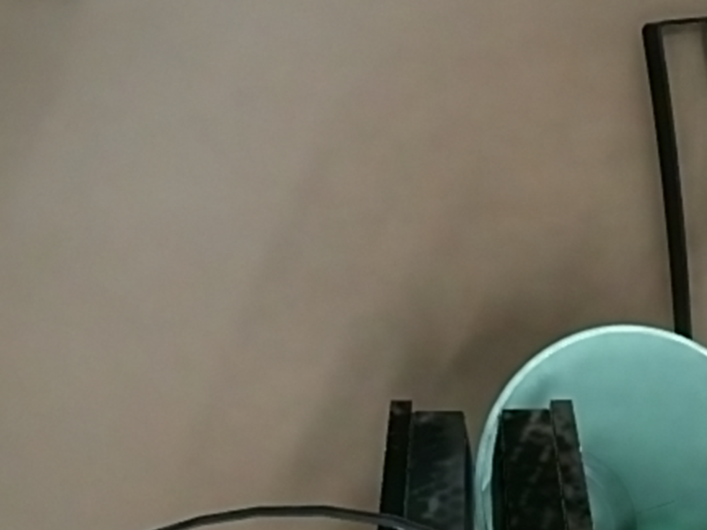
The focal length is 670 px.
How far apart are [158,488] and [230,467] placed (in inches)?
1.42

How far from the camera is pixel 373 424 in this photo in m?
0.273

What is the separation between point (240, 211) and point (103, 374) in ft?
0.295

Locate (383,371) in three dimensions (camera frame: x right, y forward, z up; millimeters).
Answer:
(12, 267, -43)

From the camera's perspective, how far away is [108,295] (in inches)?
10.05

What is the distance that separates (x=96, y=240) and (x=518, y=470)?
0.628 feet

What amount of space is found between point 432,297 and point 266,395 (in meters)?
0.078

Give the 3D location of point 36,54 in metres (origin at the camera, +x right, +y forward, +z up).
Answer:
(-0.122, 0.229, 0.081)

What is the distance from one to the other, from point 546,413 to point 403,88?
14.5 cm

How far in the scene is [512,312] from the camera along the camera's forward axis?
0.861 ft

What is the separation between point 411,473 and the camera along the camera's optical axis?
0.398ft

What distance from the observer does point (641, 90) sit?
0.239 meters

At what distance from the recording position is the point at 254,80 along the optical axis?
9.30 inches

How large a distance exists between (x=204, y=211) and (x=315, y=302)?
0.181ft

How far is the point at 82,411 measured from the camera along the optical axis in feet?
0.878

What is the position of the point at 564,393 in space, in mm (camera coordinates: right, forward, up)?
(57, 171, -35)

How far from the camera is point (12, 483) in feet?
0.903

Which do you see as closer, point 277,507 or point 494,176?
point 277,507

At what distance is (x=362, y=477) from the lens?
28.0cm
